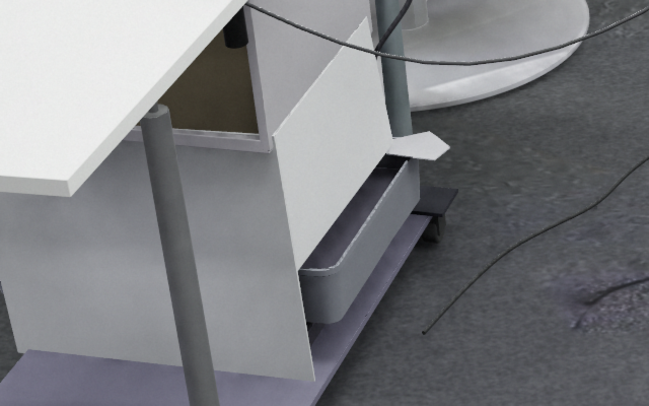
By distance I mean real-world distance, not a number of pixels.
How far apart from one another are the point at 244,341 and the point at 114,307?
206mm

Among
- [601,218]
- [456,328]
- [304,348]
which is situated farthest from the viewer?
[601,218]

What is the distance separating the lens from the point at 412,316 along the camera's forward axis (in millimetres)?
3366

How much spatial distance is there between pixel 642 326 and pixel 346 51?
0.62 m

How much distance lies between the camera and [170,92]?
2935mm

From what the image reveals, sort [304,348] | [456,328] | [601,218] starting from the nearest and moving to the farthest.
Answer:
[304,348]
[456,328]
[601,218]

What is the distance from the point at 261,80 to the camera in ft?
9.38

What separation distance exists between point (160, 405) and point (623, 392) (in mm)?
663

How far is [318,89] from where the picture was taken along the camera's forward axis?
9.988 ft

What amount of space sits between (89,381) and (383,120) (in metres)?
0.59

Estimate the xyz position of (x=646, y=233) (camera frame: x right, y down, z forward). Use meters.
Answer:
(0.520, 0.050, 3.510)

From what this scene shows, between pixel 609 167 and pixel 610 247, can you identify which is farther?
pixel 609 167

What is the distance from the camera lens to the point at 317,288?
3.05 m

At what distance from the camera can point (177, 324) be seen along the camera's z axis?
8.948ft

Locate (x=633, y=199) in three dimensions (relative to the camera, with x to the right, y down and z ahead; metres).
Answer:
(0.513, -0.006, 3.613)

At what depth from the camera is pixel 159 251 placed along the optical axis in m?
3.08

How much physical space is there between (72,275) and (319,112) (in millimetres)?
442

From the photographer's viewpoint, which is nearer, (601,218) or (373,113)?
(373,113)

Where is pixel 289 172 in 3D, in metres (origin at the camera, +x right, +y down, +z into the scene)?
(-0.048, -0.042, 2.963)

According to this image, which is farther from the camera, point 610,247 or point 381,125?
point 610,247

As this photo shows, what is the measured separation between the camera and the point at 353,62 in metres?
3.16

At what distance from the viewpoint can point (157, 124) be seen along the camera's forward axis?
2587mm

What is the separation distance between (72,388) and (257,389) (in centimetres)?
27.7
